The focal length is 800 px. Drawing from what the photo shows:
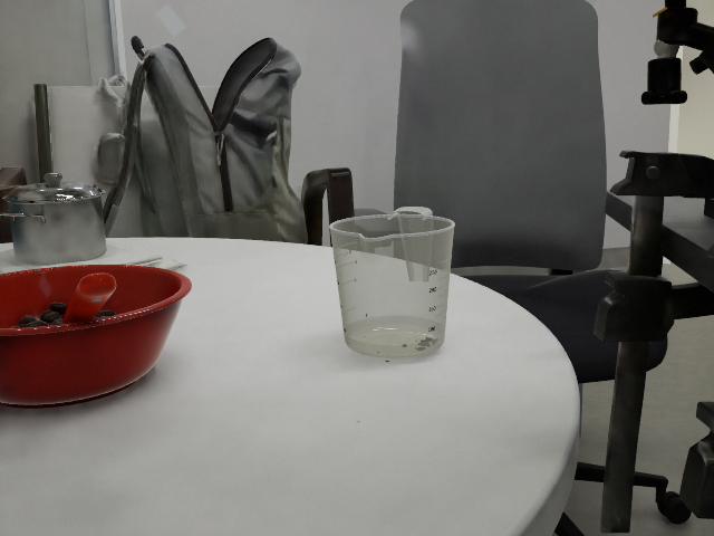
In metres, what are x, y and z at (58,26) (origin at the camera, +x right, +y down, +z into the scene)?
(-0.609, -0.493, 1.634)

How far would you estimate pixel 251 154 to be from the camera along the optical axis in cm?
128.4

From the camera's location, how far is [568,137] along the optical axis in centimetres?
167.0

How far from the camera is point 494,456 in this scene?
0.384 metres

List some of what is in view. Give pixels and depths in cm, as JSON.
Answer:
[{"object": "clear measuring cup", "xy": [375, 264], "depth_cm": 49.5}, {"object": "steel small pot", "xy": [67, 242], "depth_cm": 78.4}, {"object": "red handled spoon", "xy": [83, 302], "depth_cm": 39.7}, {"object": "backpack", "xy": [241, 133], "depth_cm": 127.3}]

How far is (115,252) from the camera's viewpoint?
0.830 m

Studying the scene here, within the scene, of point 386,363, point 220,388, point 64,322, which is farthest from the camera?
point 386,363

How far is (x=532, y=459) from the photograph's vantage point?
38.0 cm

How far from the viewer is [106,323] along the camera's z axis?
1.412ft

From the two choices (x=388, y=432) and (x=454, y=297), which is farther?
(x=454, y=297)

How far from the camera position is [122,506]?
0.347 m

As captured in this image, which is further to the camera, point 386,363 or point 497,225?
point 497,225

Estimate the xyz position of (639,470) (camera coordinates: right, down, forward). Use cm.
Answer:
(68.5, 49.1, 194.0)

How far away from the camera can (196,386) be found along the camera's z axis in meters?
0.487

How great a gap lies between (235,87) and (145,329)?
937 millimetres

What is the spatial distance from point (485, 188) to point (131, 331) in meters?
1.323

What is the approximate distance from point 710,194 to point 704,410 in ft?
0.721

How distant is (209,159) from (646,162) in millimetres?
893
